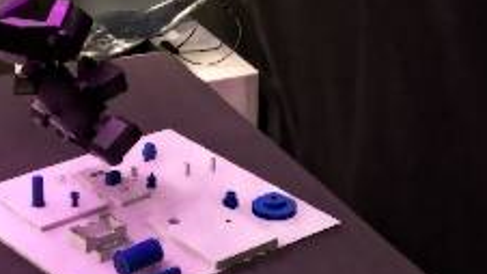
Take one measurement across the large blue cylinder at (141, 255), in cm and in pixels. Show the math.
Actual size ≈ 6.5 cm
Edges: (114, 268), (161, 247)
Size in pixels = √((161 - 114)² + (268 - 247)²) = 51 px
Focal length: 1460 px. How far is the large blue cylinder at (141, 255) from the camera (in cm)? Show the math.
Depth = focal length · actual size / size in pixels = 1460 · 6.5 / 51 = 186.1 cm
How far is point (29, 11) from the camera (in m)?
2.02
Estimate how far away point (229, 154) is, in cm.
217.3
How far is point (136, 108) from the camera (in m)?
2.31
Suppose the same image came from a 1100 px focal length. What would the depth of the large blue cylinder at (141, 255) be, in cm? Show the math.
Depth = focal length · actual size / size in pixels = 1100 · 6.5 / 51 = 140.2 cm
